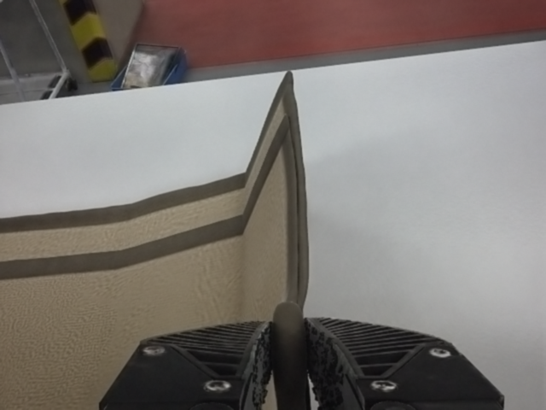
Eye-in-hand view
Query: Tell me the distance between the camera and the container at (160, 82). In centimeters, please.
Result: 204.0cm
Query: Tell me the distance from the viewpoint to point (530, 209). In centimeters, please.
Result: 34.1cm
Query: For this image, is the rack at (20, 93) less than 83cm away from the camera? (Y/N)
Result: N
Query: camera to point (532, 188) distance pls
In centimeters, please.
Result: 35.4cm
